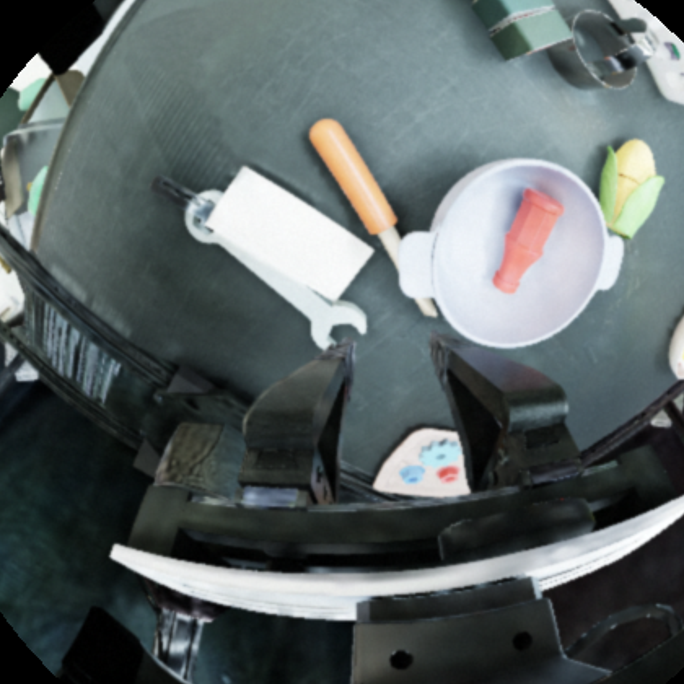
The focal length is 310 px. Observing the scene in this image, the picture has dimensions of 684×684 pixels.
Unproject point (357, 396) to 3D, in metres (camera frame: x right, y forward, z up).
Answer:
(0.015, 0.292, -0.052)

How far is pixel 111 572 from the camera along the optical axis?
0.808 feet

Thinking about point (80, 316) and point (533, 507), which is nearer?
point (533, 507)

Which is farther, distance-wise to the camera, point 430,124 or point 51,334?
point 51,334

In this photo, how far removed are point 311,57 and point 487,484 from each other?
0.772 feet

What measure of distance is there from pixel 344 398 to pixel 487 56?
223mm

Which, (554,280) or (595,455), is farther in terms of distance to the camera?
(595,455)

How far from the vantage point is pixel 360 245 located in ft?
0.663

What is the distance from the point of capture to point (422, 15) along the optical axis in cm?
10.7

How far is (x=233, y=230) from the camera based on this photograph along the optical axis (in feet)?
0.614

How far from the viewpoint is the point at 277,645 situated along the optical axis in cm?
29.1

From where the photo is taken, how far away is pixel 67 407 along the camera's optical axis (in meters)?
0.338

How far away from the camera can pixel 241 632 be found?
290 millimetres

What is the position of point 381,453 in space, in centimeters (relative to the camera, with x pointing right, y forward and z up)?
(4.7, 34.9, -13.4)

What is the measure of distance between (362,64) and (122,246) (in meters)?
0.225

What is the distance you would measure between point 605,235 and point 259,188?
0.714 ft

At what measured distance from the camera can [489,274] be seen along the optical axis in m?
0.208

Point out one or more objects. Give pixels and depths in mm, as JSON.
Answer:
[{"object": "grey blue wrench", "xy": [320, 320], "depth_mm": 231}, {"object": "red toy bottle", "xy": [518, 249], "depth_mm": 168}, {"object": "orange toy screwdriver", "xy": [328, 144], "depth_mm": 150}, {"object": "green rectangular block", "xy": [508, 43], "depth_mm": 98}, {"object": "gray metallic open cylinder", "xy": [559, 65], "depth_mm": 104}, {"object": "white toy cleaver", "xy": [321, 249], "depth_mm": 201}]
